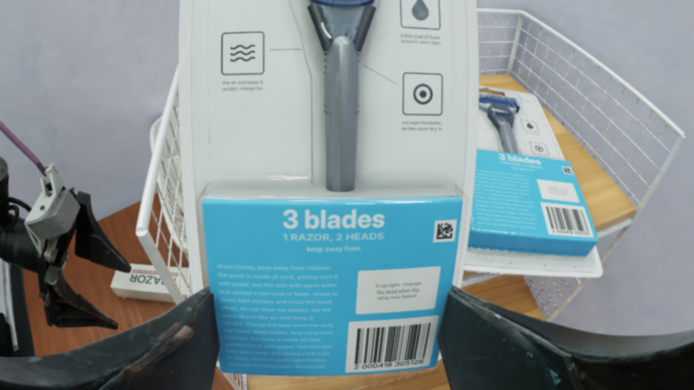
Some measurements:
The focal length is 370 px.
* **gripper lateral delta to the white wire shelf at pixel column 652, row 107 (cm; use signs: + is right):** 22.2
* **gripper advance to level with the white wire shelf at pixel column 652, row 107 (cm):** 8.4
